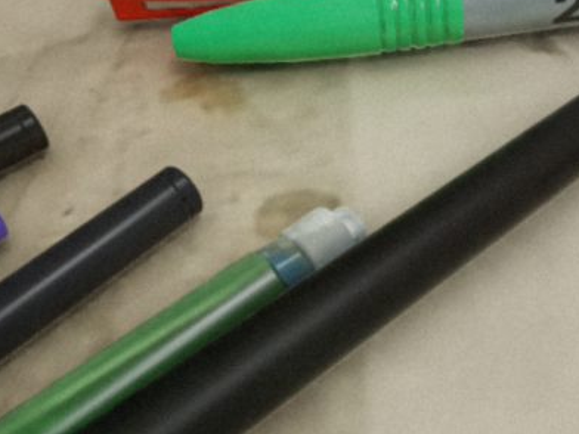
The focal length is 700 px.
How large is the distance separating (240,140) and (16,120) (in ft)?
0.118

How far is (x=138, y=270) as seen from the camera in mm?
94

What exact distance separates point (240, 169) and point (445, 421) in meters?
0.051

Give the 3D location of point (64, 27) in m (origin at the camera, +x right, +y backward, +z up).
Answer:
(-0.050, -0.156, 0.043)

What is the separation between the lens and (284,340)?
6.7 centimetres

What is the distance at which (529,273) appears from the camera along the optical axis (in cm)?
8.1

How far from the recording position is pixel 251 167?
0.106m

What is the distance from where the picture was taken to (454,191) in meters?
0.079

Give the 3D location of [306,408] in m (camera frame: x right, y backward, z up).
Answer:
(0.002, -0.074, -0.020)

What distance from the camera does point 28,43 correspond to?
153mm

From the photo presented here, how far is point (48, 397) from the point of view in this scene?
7.0 centimetres

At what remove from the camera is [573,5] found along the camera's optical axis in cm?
11.1
